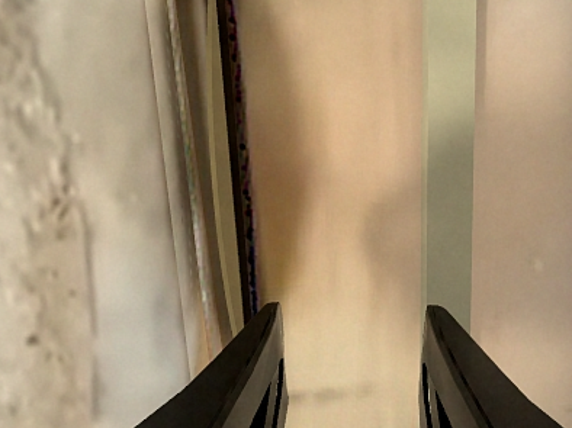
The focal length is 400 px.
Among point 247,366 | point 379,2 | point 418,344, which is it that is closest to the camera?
point 247,366

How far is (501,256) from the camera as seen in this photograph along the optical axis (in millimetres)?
129

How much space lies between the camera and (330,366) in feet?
0.478

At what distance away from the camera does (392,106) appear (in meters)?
0.124

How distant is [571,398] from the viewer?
13.6cm

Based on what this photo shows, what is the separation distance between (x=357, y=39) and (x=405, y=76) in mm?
19

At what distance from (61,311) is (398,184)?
112 millimetres

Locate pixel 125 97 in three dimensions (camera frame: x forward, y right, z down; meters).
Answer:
(0.123, -0.046, -0.035)

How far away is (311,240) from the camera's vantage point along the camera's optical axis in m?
0.137

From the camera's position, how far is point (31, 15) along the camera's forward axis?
0.122 meters

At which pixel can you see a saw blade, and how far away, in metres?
[240,311], 0.133 metres

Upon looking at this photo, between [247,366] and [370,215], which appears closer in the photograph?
[247,366]

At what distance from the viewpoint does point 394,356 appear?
142 millimetres

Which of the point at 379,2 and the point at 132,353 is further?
the point at 132,353

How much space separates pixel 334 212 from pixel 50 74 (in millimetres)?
95

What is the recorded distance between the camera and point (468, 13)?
0.347 ft

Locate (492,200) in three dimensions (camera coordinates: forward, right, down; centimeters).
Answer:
(12.6, 6.9, -0.4)
